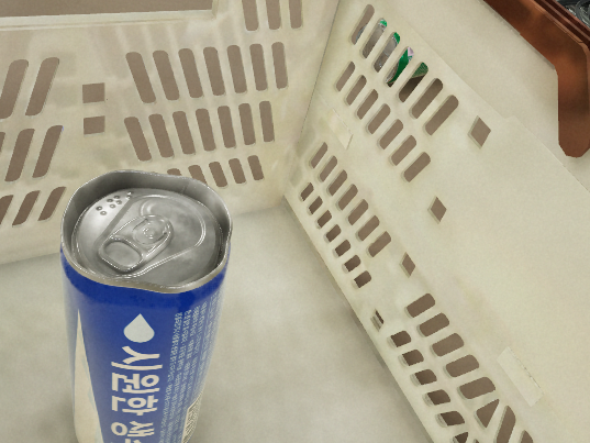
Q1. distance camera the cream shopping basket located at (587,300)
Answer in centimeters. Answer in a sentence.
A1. Looking through the camera, the cream shopping basket located at (587,300) is about 20.6 centimeters away.

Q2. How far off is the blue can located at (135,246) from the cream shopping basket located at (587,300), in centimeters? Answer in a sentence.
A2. The estimated distance from the blue can located at (135,246) to the cream shopping basket located at (587,300) is 14.8 centimeters.

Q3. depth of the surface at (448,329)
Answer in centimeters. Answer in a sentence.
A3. In camera coordinates, the surface at (448,329) has a depth of 27.5 centimeters.

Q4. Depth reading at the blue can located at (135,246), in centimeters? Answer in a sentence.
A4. The blue can located at (135,246) has a depth from the camera of 19.2 centimeters.

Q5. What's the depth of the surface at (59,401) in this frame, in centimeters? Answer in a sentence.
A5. The depth of the surface at (59,401) is 28.9 centimeters.

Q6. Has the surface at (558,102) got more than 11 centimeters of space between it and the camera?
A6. Yes

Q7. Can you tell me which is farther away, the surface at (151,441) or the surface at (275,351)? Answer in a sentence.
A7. Checking the surface at (151,441) against the surface at (275,351), the farther from the camera turns out to be the surface at (275,351).

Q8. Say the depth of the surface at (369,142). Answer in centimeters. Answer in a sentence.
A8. From where the picture was taken, the surface at (369,142) is about 30.2 centimeters away.

